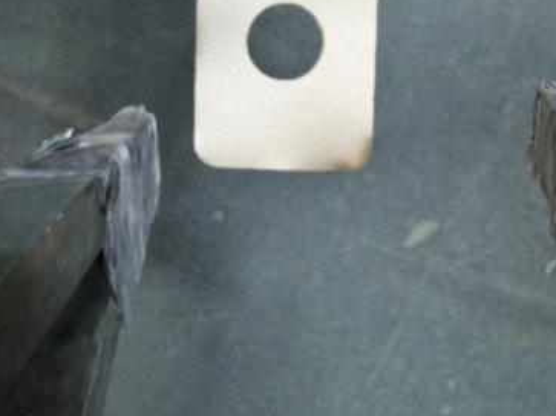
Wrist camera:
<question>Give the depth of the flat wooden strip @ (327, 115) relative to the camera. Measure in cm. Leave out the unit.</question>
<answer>17.1</answer>
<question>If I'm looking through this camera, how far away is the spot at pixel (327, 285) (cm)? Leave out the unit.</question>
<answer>25.4</answer>
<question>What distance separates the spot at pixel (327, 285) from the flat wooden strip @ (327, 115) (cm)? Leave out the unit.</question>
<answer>9.0</answer>
